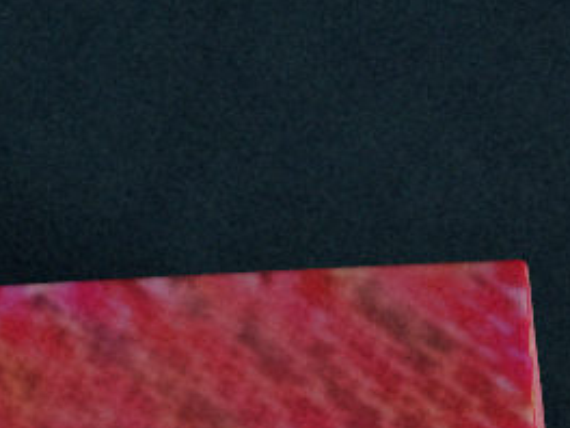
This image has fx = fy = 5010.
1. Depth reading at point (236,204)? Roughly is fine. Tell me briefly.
Point (236,204) lies at roughly 62 cm from the camera.
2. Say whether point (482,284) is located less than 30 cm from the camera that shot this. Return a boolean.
False
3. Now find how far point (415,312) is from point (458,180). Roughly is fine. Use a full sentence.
The segment joining point (458,180) and point (415,312) has a length of 9 cm.
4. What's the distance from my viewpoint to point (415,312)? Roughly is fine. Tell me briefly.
The photo places point (415,312) at a depth of 54 cm.
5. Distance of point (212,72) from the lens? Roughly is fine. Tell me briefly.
Point (212,72) is at a depth of 63 cm.
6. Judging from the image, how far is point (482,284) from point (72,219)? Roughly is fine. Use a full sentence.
The vector from point (482,284) to point (72,219) has a length of 10 cm.
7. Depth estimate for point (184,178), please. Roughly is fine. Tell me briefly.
Point (184,178) is at a depth of 62 cm.
